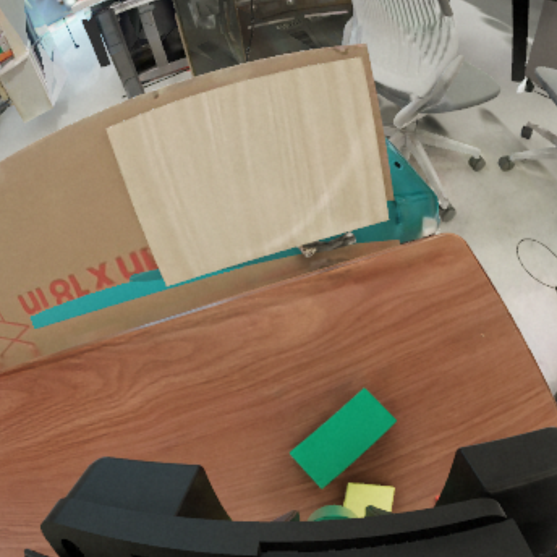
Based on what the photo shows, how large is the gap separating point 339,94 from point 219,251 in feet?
0.558

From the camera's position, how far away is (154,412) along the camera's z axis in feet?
0.791

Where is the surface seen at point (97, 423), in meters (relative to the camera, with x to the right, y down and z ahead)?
(-0.142, 0.111, 0.240)

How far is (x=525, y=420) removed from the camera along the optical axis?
19.8 centimetres

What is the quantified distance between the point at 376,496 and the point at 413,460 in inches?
1.49

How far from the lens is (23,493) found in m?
0.211

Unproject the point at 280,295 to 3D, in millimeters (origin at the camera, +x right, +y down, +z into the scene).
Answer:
(2, 13, 278)

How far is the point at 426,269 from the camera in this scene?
273mm

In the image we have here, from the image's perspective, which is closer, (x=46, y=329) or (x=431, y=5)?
(x=46, y=329)

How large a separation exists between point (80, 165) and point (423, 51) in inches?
35.49

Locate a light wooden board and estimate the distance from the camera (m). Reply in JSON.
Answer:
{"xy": [303, 183], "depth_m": 0.299}

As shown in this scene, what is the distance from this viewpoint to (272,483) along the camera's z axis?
0.677ft

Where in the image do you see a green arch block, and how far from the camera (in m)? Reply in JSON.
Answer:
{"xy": [373, 425], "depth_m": 0.192}

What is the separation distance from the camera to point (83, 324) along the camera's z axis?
0.326 metres

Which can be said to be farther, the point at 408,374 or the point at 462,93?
the point at 462,93

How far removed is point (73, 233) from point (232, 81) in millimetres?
189

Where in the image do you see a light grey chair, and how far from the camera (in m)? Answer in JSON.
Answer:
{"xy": [384, 5], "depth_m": 0.733}

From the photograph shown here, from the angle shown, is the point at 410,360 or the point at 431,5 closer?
the point at 410,360

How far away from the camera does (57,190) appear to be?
267 millimetres

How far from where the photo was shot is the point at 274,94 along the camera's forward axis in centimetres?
26.3
